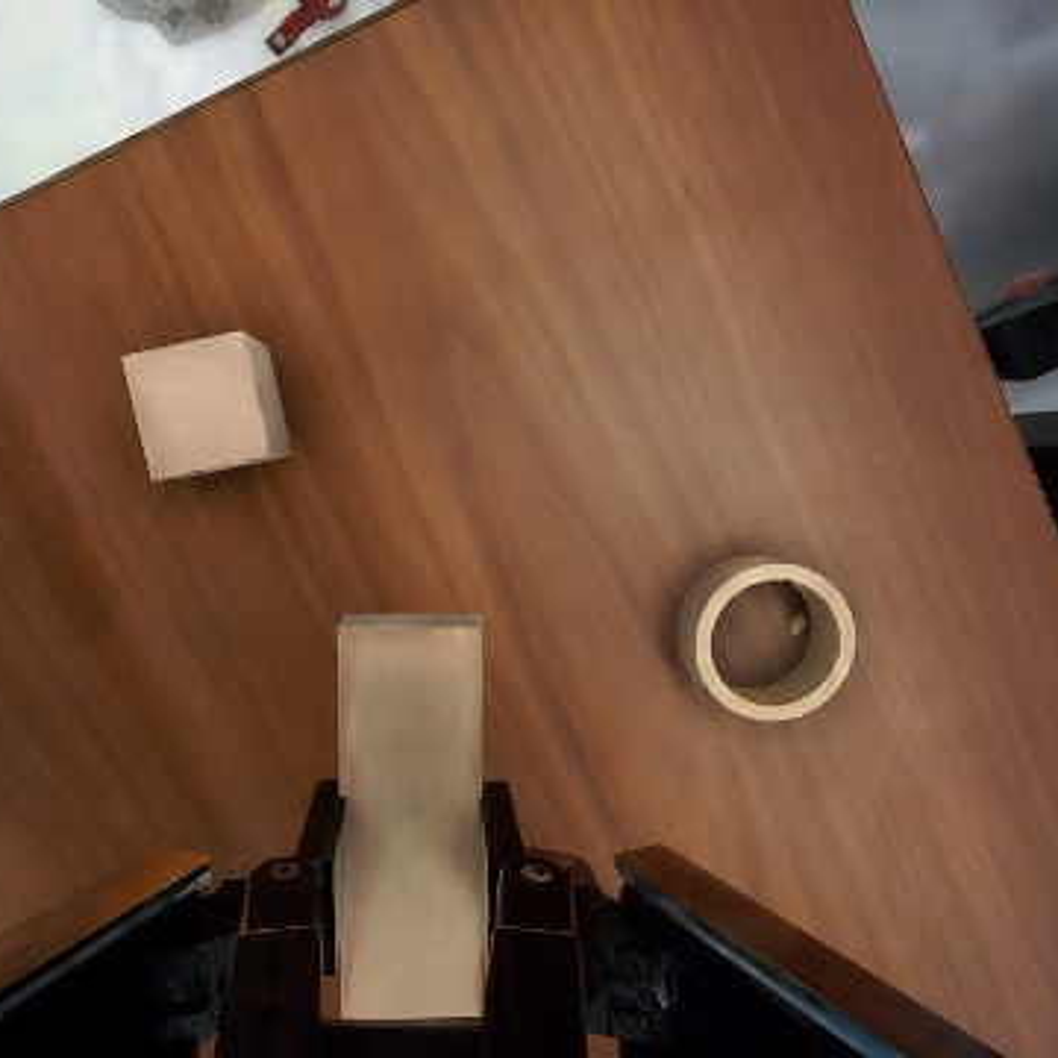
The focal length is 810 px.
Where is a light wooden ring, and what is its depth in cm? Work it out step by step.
Pixel: (692, 624)
Endpoints: (682, 611), (849, 666)
Apparent size = √((849 − 682)² + (666 − 611)²) = 176 px
Actual size ≈ 4.3 cm
Depth = focal length × actual size ÷ apparent size = 810 × 4.3 ÷ 176 = 19.8 cm
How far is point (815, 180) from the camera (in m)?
0.205
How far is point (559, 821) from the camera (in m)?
0.223
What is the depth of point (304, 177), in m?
0.205
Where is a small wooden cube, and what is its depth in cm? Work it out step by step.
Pixel: (195, 404)
Endpoints: (138, 420), (275, 390)
Apparent size = √((275 − 138)² + (420 − 390)²) = 140 px
Actual size ≈ 3.3 cm
Depth = focal length × actual size ÷ apparent size = 810 × 3.3 ÷ 140 = 19.1 cm
